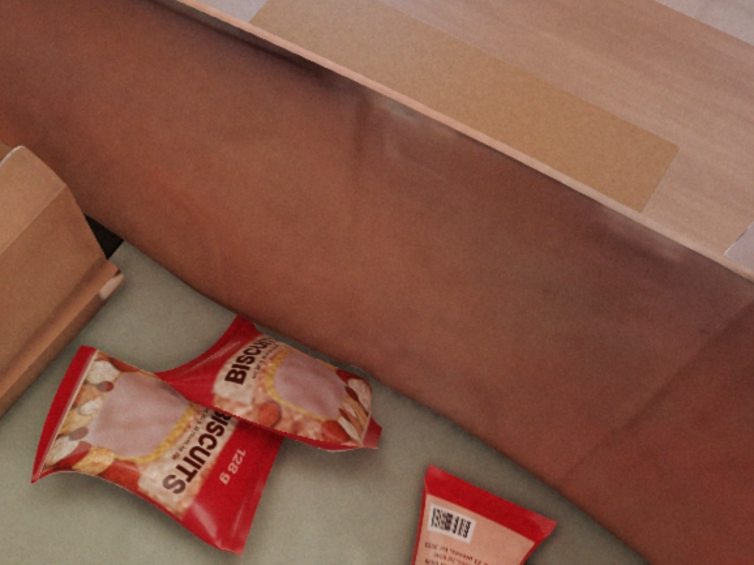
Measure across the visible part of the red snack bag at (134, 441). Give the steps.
True span ≈ 20.2 cm
Edges: (49, 410), (263, 489)
Span in the image = √((263 - 49)² + (489 - 410)²) = 228 px
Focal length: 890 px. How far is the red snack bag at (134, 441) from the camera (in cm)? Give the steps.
Depth = focal length · true span / span in the image = 890 · 20.2 / 228 = 78.9 cm
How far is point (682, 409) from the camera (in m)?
0.531
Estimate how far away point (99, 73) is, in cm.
64.6
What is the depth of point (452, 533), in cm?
73.3
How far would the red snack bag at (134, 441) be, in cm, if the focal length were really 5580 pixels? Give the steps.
Depth = focal length · true span / span in the image = 5580 · 20.2 / 228 = 494.4 cm
